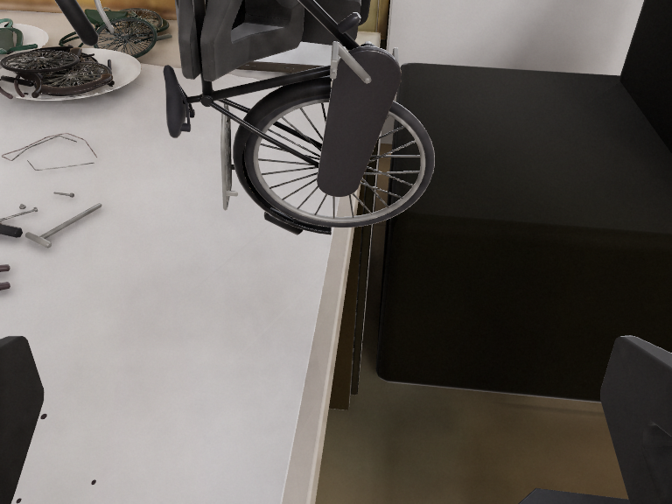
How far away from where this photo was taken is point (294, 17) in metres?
0.232

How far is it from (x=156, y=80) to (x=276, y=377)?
40.3 cm

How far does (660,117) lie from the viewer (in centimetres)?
128.9

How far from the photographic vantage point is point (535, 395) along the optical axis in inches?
48.44

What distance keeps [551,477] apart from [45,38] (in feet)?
3.410

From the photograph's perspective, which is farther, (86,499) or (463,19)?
(463,19)

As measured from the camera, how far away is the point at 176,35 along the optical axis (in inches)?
28.10

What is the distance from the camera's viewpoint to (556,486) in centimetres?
108.1

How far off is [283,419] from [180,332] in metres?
0.080

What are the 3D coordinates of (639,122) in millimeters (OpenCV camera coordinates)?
(662, -282, 1336)

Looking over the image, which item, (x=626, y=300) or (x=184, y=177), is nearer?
(x=184, y=177)

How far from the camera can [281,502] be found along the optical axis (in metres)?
0.249

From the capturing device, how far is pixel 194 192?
436 millimetres

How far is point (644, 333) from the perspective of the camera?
1.099 metres

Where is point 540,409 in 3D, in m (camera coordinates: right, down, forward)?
(0.407, 0.313, 1.218)

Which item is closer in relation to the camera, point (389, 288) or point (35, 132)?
point (35, 132)

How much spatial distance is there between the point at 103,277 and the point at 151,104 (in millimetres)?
248

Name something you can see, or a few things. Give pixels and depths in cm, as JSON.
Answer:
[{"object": "dark green model", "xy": [6, 35], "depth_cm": 63.8}, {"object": "black wheel", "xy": [68, 54], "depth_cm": 58.4}, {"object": "spoked bicycle model", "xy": [124, 40], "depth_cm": 65.2}, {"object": "black model bicycle", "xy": [375, 90], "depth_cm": 18.4}]
